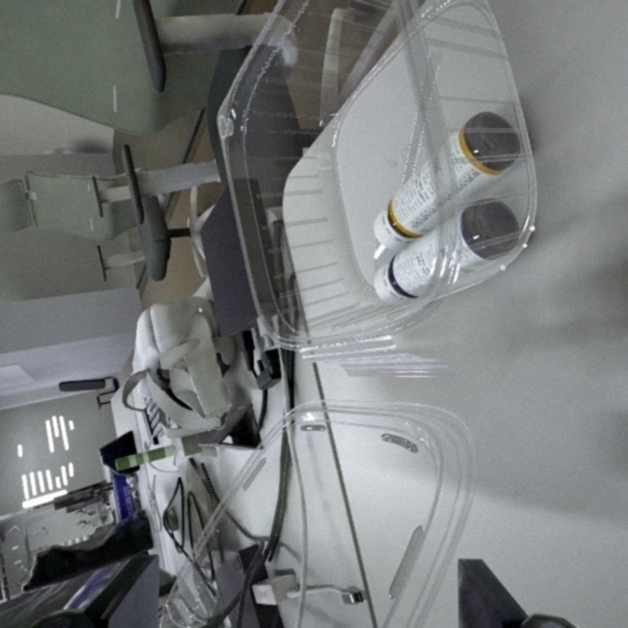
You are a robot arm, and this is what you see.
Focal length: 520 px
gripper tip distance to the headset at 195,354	402 mm.
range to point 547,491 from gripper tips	113 mm.
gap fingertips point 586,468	113 mm.
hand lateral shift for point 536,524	Right: 98 mm.
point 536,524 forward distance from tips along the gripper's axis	62 mm.
